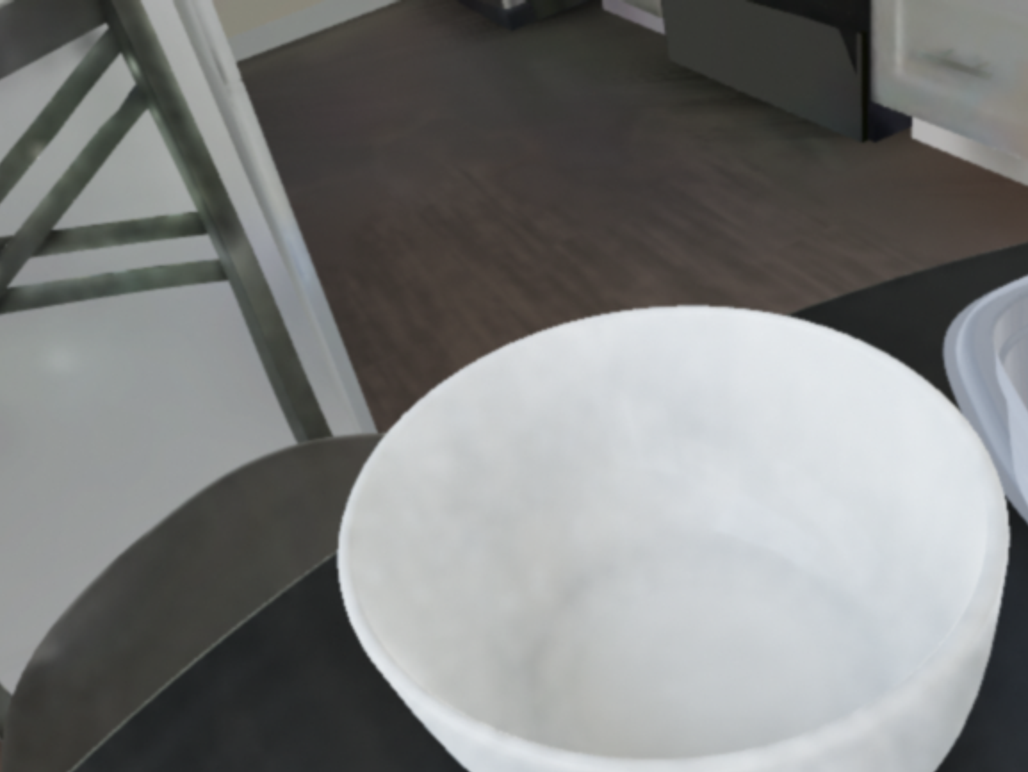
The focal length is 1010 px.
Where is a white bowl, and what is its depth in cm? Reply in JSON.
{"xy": [524, 576], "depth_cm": 32.0}
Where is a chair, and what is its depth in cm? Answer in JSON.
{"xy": [100, 665], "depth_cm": 77.1}
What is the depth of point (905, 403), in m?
0.26
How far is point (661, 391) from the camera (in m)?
0.32
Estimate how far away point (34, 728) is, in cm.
74.2
